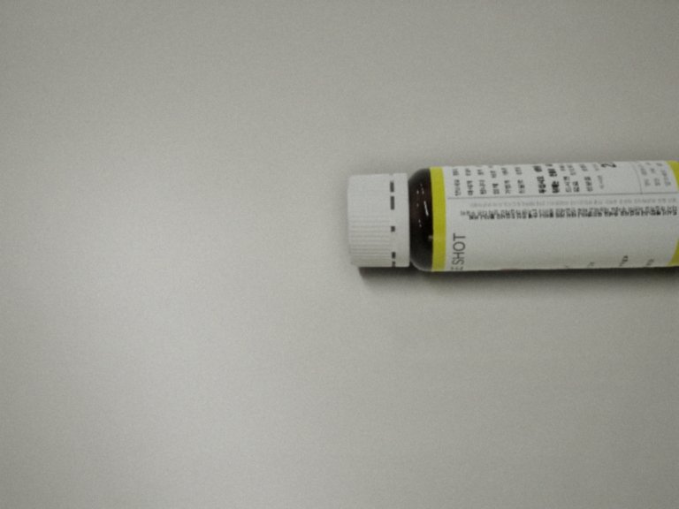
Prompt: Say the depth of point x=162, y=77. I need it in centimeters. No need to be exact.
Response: Roughly 21 centimetres from the viewpoint.

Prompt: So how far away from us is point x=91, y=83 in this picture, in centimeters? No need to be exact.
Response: I'd estimate 22 centimetres.

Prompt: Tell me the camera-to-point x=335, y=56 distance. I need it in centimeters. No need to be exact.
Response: Point x=335, y=56 sits about 21 centimetres away.

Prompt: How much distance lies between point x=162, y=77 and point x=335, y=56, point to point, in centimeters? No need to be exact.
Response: Best guess: 5 centimetres.

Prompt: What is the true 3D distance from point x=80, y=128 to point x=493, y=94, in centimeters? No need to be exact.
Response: Roughly 11 centimetres.

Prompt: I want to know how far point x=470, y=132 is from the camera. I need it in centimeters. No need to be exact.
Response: Looks like 20 centimetres.

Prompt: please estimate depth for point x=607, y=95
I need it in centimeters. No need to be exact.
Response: It's 20 centimetres away.

